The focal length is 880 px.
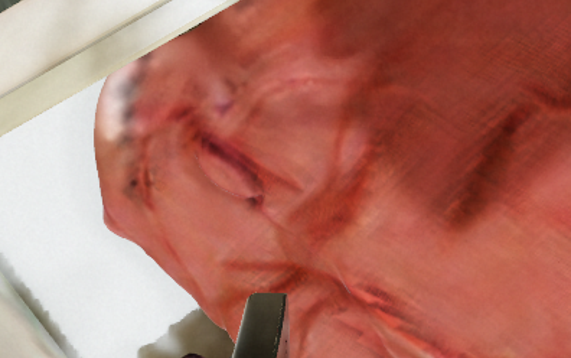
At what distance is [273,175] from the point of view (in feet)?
1.313

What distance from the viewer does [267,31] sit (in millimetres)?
365

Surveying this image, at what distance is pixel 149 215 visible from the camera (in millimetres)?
411

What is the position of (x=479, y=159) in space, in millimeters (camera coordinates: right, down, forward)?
(82, -8, 365)

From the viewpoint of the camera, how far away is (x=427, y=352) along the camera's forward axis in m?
0.368

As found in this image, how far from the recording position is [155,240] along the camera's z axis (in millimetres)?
419

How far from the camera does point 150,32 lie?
28.0 centimetres

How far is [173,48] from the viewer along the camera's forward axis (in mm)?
403

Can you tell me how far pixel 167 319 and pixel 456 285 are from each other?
177mm

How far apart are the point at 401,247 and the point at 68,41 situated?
0.177 m

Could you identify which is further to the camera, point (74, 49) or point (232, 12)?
point (232, 12)

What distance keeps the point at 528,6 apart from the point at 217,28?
129mm

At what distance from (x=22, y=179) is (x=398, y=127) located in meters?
0.200

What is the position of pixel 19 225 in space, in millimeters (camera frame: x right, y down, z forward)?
(-136, 24, 462)

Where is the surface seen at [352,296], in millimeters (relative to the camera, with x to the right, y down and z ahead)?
(29, 51, 379)

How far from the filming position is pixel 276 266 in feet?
1.350

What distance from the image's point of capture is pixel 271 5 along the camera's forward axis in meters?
0.354

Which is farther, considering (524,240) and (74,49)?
(524,240)

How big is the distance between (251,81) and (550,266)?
151 millimetres

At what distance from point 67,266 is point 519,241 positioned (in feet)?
0.783
